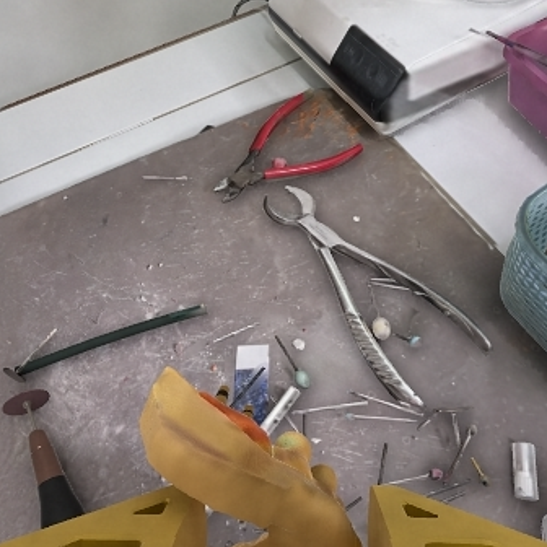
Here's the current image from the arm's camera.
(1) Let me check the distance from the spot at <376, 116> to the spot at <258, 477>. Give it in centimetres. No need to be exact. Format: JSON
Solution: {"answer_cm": 37}
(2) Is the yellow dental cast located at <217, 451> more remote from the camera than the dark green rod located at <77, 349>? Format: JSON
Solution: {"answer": false}
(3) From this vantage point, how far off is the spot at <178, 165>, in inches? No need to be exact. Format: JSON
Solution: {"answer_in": 17}
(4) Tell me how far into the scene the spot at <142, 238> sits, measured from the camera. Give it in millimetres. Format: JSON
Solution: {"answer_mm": 390}
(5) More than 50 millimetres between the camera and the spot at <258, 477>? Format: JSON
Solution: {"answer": true}
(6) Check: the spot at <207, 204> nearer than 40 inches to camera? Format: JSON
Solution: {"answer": true}
